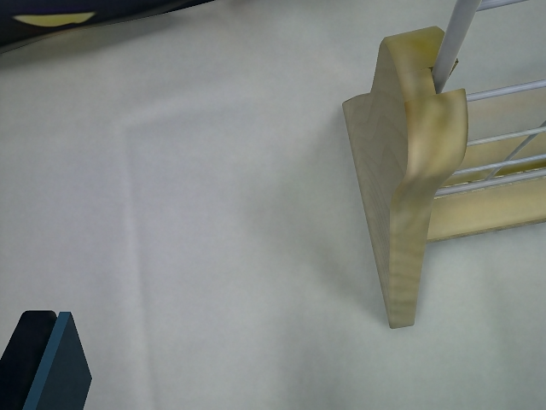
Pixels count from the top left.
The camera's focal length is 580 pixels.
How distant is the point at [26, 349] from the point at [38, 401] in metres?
~0.011m

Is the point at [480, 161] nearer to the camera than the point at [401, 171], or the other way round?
The point at [401, 171]

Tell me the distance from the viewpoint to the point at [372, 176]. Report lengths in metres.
~0.222m

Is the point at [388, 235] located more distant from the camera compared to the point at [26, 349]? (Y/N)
Y

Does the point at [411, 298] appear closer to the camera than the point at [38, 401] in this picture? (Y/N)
N

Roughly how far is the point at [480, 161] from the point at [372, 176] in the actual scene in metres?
~0.094m

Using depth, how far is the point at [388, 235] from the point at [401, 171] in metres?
~0.065m

